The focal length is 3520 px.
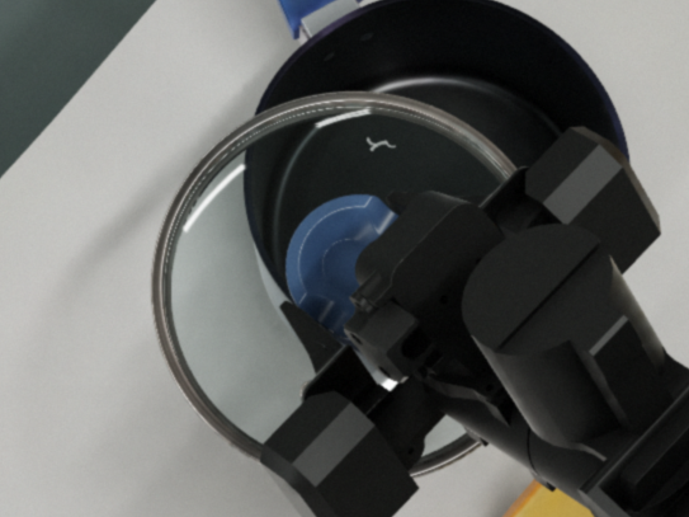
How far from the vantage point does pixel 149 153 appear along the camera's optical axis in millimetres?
1640

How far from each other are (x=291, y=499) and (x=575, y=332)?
188 mm

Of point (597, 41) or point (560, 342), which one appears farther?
point (597, 41)

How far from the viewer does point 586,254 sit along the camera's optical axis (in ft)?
4.084

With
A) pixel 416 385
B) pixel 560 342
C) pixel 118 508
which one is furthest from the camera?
pixel 118 508

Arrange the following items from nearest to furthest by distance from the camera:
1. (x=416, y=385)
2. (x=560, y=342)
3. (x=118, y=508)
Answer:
(x=560, y=342) → (x=416, y=385) → (x=118, y=508)

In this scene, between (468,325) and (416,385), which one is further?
(416,385)

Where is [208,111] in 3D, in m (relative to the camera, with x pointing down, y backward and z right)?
(-0.069, -1.645, -0.064)

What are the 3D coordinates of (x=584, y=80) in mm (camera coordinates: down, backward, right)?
(-79, -1567, 107)

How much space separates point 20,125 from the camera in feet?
7.971

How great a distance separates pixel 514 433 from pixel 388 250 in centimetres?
8.4

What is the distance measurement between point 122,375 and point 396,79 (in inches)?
7.46

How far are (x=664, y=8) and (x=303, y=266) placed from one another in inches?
12.15

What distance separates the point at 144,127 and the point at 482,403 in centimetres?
35.8

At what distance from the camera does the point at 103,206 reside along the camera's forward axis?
1632 millimetres

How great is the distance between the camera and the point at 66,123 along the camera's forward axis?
1.643m

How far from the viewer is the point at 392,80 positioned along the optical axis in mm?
1646

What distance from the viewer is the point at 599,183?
54.12 inches

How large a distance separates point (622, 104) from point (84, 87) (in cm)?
25.2

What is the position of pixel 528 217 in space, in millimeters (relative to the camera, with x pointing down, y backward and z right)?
(-16, -1378, 72)

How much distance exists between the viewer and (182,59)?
165.2cm

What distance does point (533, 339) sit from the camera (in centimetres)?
123.3

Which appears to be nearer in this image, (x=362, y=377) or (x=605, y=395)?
(x=605, y=395)
